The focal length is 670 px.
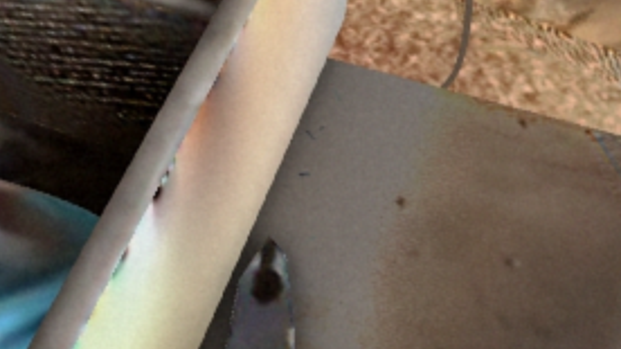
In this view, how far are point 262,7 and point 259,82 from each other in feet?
0.108

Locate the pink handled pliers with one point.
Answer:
(268, 345)

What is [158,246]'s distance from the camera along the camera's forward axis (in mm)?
196

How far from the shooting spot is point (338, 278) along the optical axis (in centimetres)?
31.1

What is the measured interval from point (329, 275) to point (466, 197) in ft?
0.272

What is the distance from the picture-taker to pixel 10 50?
0.908 feet

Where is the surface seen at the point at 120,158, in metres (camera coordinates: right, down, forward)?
(-0.089, -0.007, 0.312)

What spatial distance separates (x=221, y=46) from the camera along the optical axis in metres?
0.211

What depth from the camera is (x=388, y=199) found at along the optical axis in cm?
33.6

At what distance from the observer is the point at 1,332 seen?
20.1cm

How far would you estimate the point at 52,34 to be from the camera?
25.8cm

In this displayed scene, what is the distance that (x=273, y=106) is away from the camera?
289 millimetres

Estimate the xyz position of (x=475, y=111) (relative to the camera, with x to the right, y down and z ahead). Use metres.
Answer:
(0.088, -0.032, 0.369)
